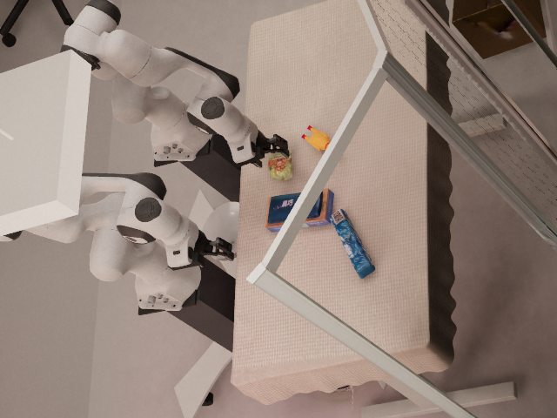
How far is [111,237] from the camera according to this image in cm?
423.7

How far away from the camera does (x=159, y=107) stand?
4540mm

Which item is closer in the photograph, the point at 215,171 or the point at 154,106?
the point at 154,106

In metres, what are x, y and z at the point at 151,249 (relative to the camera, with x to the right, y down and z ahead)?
(-0.358, 0.114, 4.350)

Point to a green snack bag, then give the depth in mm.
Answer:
(281, 171), 4492 mm

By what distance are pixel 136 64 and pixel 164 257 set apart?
0.583 m

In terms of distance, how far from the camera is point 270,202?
442.5cm

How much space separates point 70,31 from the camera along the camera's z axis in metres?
4.191

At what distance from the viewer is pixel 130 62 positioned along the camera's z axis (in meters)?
4.155

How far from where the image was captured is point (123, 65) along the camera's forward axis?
4.161m

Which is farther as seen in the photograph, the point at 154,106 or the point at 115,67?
the point at 154,106

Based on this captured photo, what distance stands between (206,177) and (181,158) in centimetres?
16.1

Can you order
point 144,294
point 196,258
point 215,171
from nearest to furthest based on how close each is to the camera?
point 196,258 → point 144,294 → point 215,171

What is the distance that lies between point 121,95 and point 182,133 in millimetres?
292

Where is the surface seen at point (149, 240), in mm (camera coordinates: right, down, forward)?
(-329, 81, 3922)

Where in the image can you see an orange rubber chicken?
(321, 140)

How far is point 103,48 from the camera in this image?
4.161 metres

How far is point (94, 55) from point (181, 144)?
0.607 meters

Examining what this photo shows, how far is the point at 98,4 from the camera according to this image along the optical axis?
4187mm

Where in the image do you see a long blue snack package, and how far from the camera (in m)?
(368,267), 4.177 m
